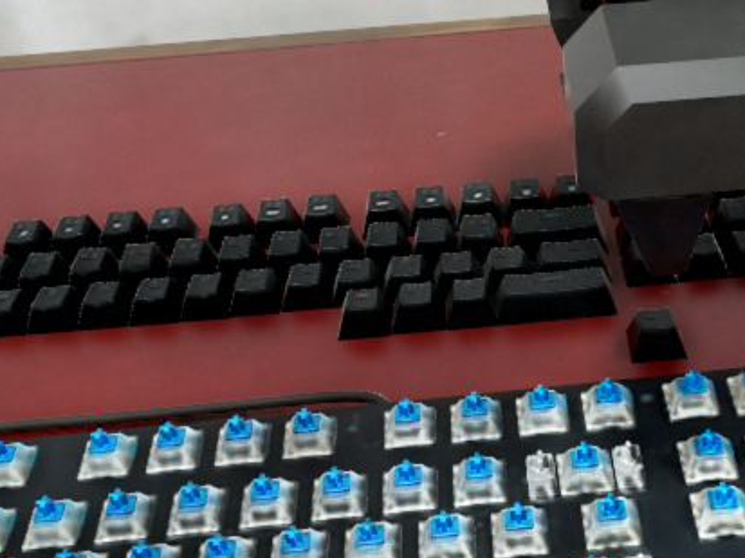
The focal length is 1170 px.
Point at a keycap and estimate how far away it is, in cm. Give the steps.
Location: (657, 344)
Edge pixels: (627, 339), (681, 332)
Span in pixels = √((681 − 627)² + (339 − 332)²) = 54 px
True span ≈ 1.9 cm
Depth = focal length × true span / span in pixels = 1170 × 1.9 / 54 = 41.2 cm
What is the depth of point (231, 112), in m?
0.545
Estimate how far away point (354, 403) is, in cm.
37.4
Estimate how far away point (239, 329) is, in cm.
41.0
